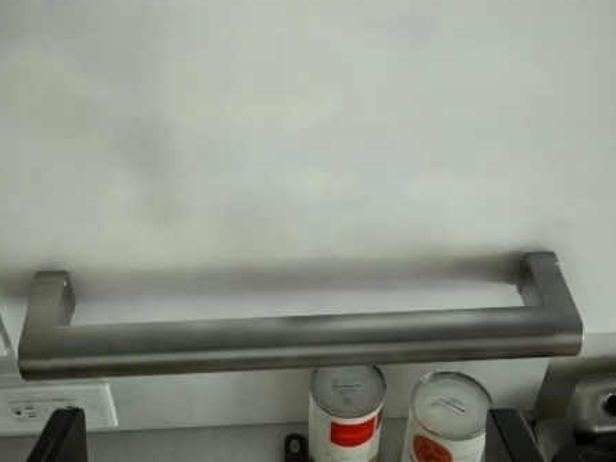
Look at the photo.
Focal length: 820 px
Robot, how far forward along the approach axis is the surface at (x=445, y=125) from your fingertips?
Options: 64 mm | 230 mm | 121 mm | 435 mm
64 mm
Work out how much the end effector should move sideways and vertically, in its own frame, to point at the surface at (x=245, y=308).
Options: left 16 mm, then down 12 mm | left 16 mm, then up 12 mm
left 16 mm, then down 12 mm
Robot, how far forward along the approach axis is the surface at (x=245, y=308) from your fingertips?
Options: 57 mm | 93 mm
93 mm
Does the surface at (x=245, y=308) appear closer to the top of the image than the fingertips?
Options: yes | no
yes
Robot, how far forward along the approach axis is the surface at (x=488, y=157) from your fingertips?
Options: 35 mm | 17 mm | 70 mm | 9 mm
70 mm
